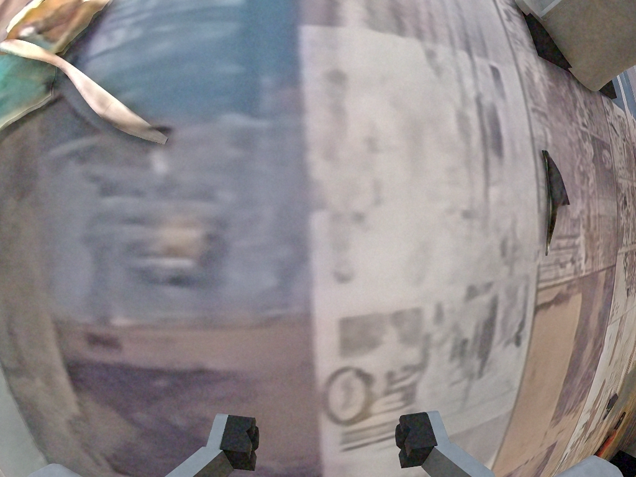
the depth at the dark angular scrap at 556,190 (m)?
Approx. 0.167m.
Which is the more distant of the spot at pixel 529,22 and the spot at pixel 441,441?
The spot at pixel 529,22.
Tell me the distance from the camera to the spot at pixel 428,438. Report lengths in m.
Approx. 0.078m.
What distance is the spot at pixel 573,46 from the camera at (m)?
Approx. 0.144m.
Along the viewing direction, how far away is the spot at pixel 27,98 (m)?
Approx. 0.102m.
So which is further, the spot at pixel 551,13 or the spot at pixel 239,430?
The spot at pixel 551,13.
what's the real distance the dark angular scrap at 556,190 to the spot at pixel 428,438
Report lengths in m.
Approx. 0.203m.
